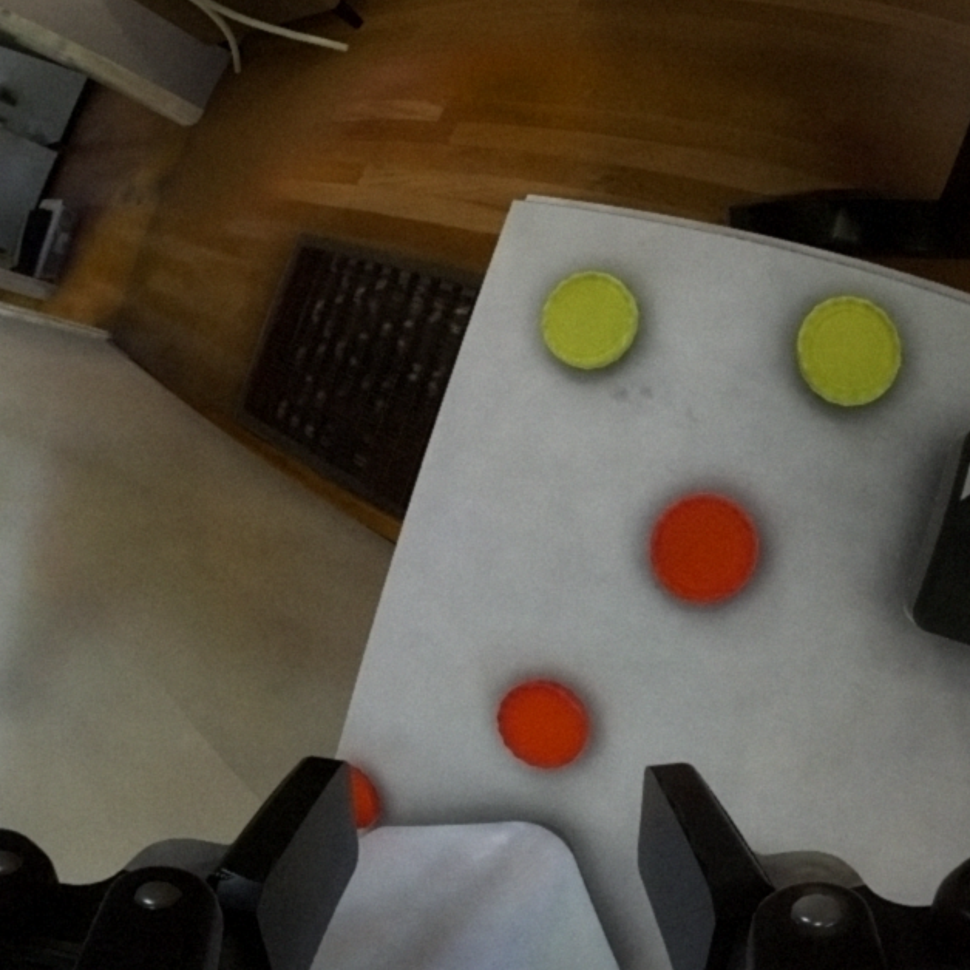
**Question:** Fingertips: closer than 270 mm to the yellow token @ column 865, row 357?
**Answer:** Yes

**Question:** How far do the fingertips need to slide left or right to match up with the red token @ column 546, row 732?
**Answer:** 13 mm right

**Question:** Would the red token @ column 546, row 732 remain out ahead of the end effector after it moves 53 mm forward?
**Answer:** Yes

**Question:** Is the gap between the fingertips and pixel column 320, row 717 smaller than 200 mm?
**Answer:** No

**Question:** sideways offset pixel column 908, row 717 vs gripper
**Answer:** 122 mm right

